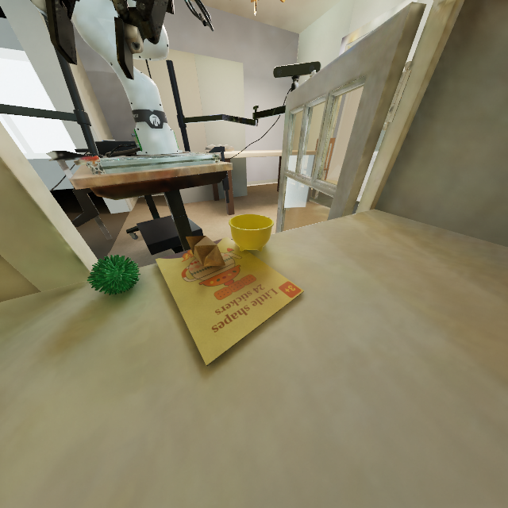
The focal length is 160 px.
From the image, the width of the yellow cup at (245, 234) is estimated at 51 mm.
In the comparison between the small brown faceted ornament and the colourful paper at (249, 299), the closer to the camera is the colourful paper.
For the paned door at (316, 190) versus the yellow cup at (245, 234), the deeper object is the paned door.
